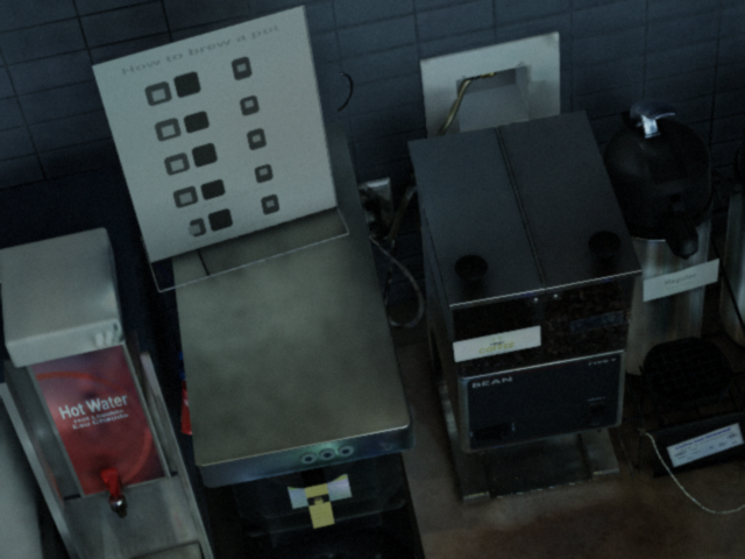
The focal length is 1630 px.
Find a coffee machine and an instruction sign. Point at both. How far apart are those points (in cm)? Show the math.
Coffee machine: at (547, 248), depth ≈ 185.2 cm
Instruction sign: at (270, 189), depth ≈ 178.5 cm
Difference across the image ≈ 31.7 cm
Depth difference = 185.2 - 178.5 = 6.7 cm
Straight-line distance = √(difference across the image² + depth difference²) = √(31.7² + 6.7²) = 32.4 cm
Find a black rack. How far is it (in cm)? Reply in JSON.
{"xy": [718, 433], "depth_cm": 207.8}
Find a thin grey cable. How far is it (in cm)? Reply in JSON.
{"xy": [389, 280], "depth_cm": 223.0}
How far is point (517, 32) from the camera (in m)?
2.040
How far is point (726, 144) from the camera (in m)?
2.267
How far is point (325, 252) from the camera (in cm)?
179.9
